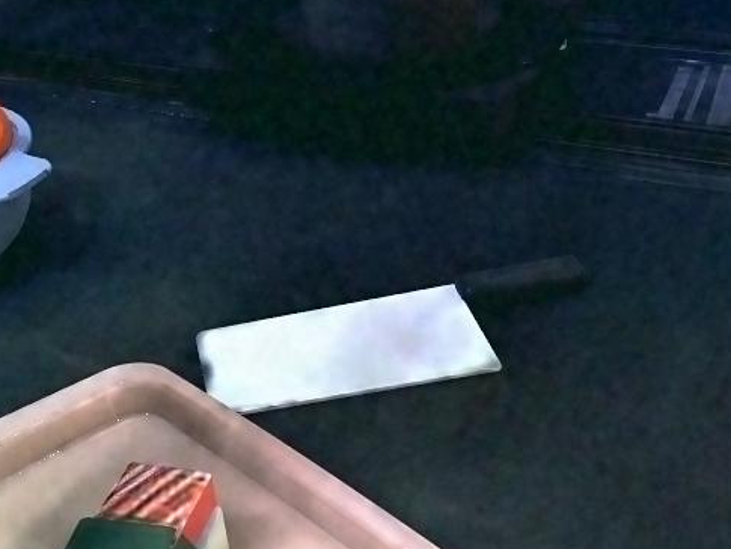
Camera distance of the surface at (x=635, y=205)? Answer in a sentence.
The depth of the surface at (x=635, y=205) is 46.5cm.

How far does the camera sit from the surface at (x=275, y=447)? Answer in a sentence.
The camera is separated from the surface at (x=275, y=447) by 31.1cm.

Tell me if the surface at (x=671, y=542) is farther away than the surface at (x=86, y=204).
no

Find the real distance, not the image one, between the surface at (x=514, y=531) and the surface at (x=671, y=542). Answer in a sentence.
A straight line from the surface at (x=514, y=531) to the surface at (x=671, y=542) would be 4.8cm long.

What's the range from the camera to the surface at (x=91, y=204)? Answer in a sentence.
From the look of it, the surface at (x=91, y=204) is 49.0cm from the camera.

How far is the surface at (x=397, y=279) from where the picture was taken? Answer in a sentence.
The range from the camera to the surface at (x=397, y=279) is 41.8cm.

